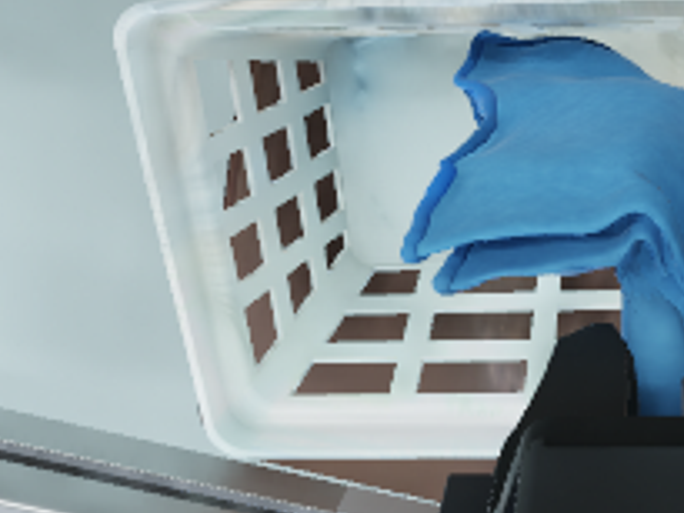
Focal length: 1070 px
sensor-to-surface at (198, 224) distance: 24.2 centimetres
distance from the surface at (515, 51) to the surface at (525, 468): 16.9 centimetres
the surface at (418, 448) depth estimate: 24.1 centimetres
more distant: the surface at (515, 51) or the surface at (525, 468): the surface at (515, 51)
